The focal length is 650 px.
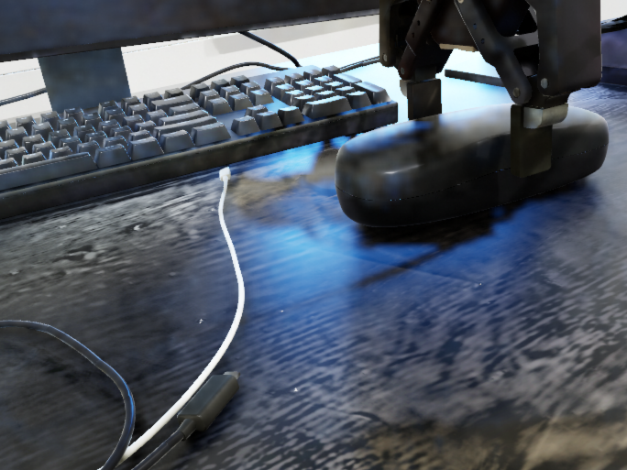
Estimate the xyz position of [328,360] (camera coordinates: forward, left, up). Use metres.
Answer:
(0.250, -0.006, -0.048)

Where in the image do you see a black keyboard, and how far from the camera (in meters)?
(170, 123), 0.509 meters

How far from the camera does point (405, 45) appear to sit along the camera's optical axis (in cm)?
41.6

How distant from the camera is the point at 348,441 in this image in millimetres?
208

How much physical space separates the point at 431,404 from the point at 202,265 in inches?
6.30

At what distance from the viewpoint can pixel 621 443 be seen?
0.195 meters

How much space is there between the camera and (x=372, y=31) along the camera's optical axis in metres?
1.110

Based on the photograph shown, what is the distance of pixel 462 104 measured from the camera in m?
0.598

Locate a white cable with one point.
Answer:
(167,416)

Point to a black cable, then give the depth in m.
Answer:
(205, 404), 0.218 m

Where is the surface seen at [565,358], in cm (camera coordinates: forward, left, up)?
(23.6, -9.1, -4.5)

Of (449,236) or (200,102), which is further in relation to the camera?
(200,102)

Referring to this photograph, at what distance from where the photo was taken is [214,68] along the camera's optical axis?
98.9 centimetres

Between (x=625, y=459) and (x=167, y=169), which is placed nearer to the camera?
(x=625, y=459)

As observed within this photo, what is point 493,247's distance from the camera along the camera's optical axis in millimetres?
324

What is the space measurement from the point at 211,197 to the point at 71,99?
246 millimetres

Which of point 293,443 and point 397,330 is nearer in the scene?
point 293,443

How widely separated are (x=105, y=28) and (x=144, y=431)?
1.229 ft

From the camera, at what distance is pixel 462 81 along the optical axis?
27.26 inches

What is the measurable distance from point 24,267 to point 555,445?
0.288 m
